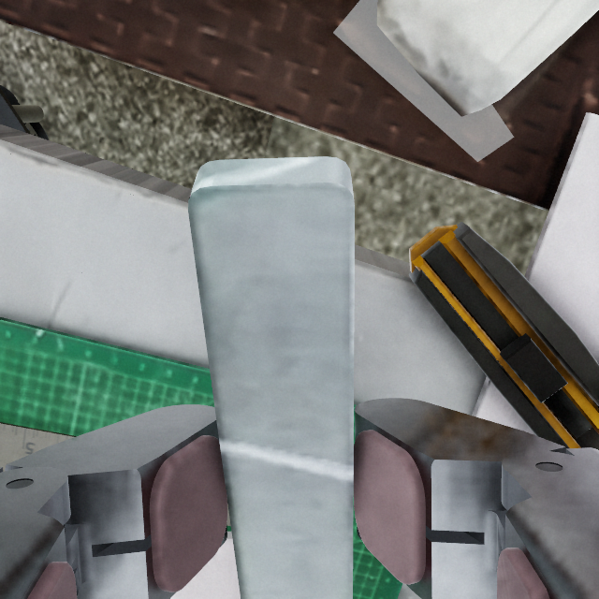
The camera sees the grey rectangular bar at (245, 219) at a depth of 0.131 m.
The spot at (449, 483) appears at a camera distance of 0.142 m.
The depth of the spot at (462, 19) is 0.238 m.
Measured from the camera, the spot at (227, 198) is 0.129 m away.
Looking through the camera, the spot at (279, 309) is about 0.143 m away.
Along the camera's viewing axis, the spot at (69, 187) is 0.247 m out.
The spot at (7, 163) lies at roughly 0.245 m from the camera.
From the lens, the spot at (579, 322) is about 0.256 m away.
